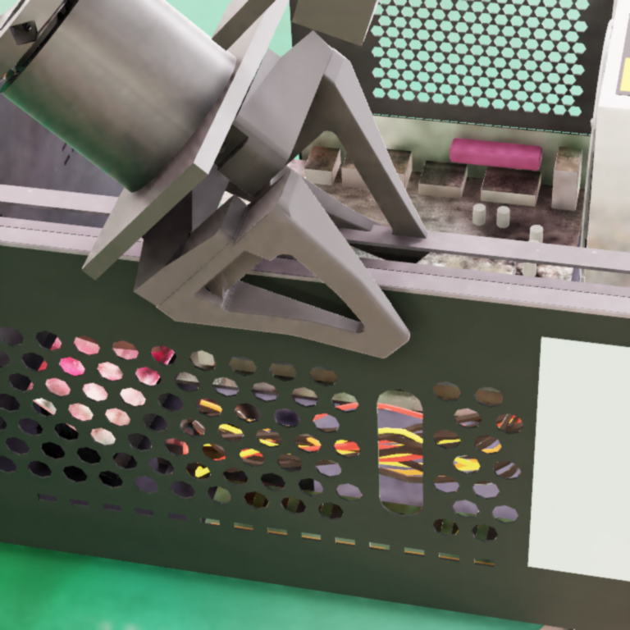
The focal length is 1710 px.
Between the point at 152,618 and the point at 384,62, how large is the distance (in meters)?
0.427

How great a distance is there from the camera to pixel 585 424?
1.992ft

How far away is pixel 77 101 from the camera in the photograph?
0.537 metres

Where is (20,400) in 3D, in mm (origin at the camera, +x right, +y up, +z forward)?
(-115, -34, 669)

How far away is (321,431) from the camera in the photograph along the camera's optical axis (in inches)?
25.25

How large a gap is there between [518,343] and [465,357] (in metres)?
0.021

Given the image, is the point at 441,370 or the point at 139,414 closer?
the point at 441,370

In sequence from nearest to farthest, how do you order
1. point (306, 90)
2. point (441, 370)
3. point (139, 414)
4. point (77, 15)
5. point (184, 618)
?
1. point (77, 15)
2. point (306, 90)
3. point (441, 370)
4. point (139, 414)
5. point (184, 618)

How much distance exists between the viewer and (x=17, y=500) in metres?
0.711

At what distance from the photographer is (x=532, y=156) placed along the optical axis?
2.803ft

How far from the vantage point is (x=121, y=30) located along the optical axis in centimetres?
53.4

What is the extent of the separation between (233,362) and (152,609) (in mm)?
124

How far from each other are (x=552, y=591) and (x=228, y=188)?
20.5 centimetres

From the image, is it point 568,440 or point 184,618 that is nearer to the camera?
point 568,440

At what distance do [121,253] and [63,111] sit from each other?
49 mm

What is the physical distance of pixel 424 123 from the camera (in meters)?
0.867

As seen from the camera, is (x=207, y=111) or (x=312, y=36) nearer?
(x=207, y=111)

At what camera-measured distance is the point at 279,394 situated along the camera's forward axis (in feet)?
2.078

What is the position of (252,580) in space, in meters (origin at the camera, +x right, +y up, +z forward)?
(-0.026, -0.110, 0.710)

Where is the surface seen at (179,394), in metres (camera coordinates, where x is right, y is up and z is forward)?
(-0.051, -0.030, 0.646)

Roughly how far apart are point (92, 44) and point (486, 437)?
24.3cm

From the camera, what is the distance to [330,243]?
543mm

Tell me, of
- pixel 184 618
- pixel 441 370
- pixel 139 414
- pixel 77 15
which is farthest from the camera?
pixel 184 618
